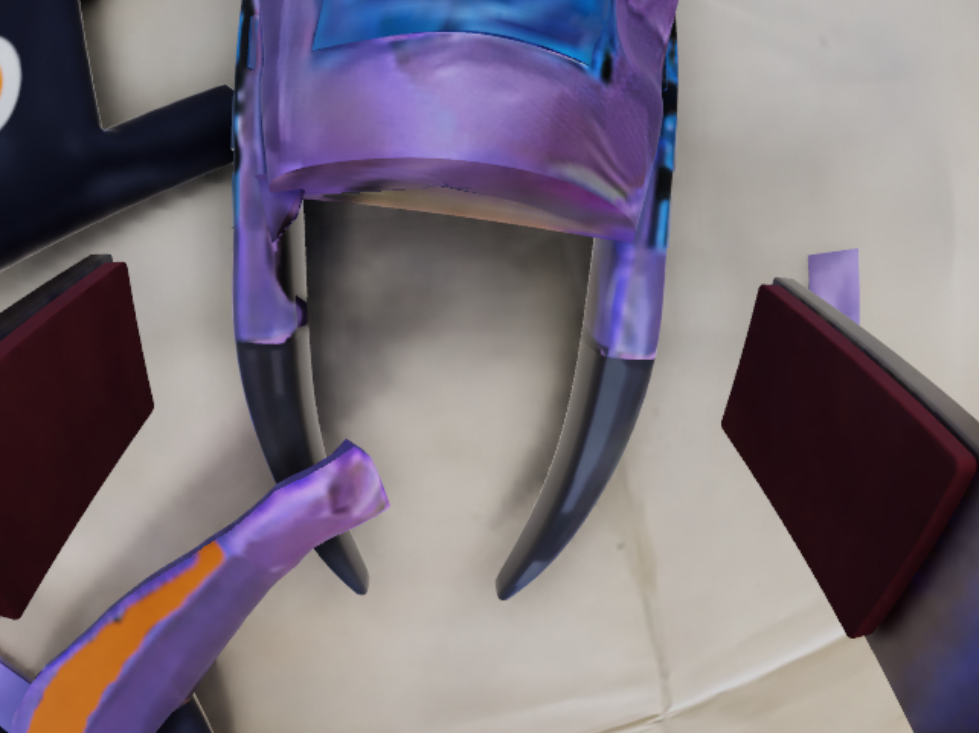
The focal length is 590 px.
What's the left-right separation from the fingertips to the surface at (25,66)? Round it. 0.08 m left
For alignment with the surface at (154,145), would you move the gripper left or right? left
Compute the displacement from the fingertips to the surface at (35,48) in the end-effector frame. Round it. 0.07 m left / 0.05 m up / 0.03 m forward
